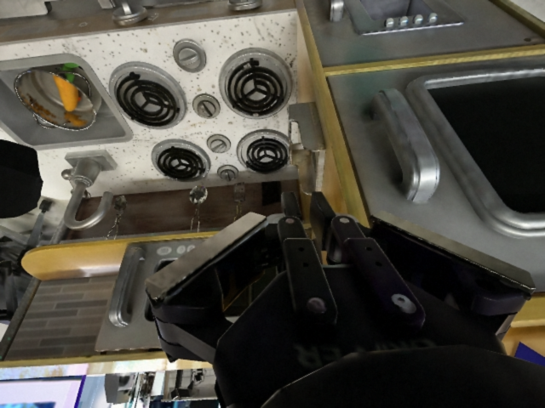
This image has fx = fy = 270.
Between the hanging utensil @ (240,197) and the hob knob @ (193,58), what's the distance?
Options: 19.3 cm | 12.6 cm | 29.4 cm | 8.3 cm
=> 29.4 cm
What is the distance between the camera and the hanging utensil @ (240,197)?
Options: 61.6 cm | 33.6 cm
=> 61.6 cm
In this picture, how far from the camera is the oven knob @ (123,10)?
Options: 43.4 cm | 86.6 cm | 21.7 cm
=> 43.4 cm
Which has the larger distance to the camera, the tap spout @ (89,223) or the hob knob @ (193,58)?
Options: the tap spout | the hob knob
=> the tap spout
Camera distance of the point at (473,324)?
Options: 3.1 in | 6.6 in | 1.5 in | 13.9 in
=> 3.1 in
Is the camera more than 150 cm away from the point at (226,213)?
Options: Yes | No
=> No
